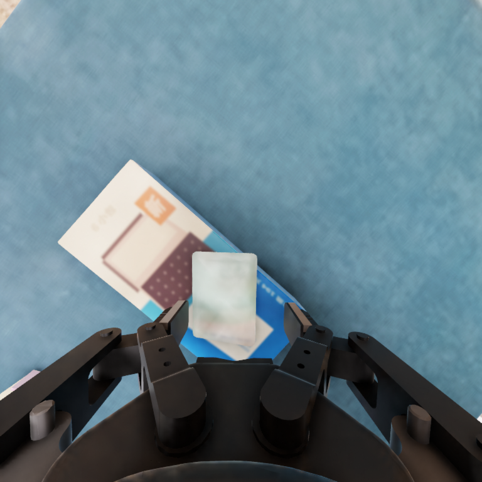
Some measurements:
[INFO] claw alignment to the pale green small packet at <215, 276> (cm; use signs: + is right and down): [-1.8, -2.4]
[INFO] the pale green small packet at <215, 276> ahead of fingertips along the approach axis (cm): 1.9
[INFO] fingertip-to-point at <430, 121> distance (cm): 29.6
[INFO] TCP to the point at <353, 406> along tool axis (cm): 7.7
[INFO] vertical aim offset for the point at <353, 406>, gripper frame (cm; positive means down): 15.1
[INFO] the point at <432, 10> side relative to gripper (left/right): right
